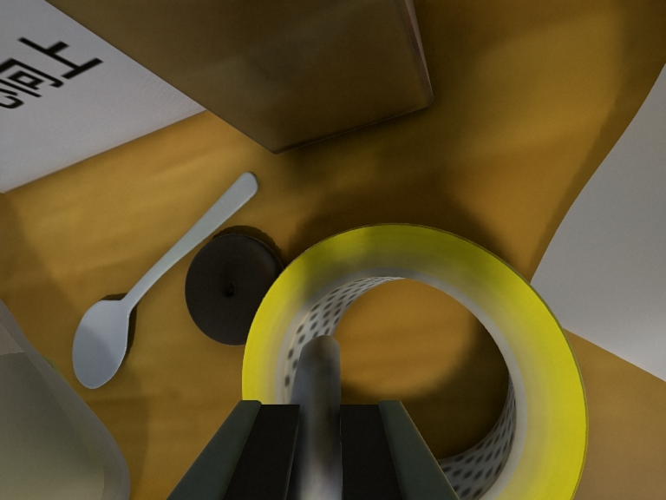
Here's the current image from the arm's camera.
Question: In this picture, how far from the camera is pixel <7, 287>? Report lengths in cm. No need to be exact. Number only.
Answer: 28

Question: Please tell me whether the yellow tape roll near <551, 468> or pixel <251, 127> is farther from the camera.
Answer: pixel <251, 127>

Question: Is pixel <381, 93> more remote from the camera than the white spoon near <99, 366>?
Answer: no

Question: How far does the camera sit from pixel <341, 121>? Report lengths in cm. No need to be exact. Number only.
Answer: 18

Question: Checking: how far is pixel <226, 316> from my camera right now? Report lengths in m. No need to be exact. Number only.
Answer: 0.19

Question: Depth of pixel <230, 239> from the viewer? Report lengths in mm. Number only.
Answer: 197

